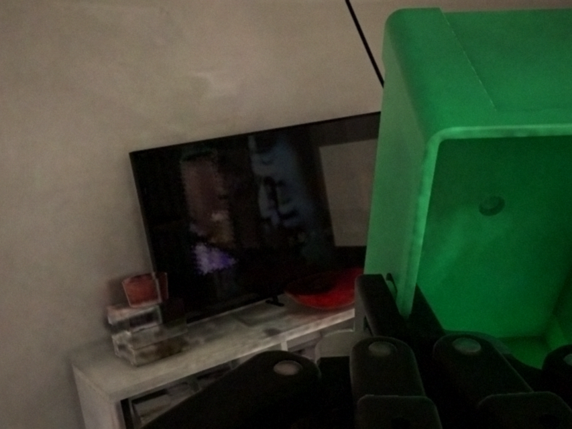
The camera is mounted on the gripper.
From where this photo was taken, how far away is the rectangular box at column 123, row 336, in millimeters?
1963
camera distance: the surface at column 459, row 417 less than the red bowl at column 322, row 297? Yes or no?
yes
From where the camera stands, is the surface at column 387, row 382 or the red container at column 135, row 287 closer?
surface at column 387, row 382
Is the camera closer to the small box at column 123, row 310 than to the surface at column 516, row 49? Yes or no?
no
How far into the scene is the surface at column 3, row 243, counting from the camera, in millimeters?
1966
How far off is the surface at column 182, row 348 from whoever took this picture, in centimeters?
199
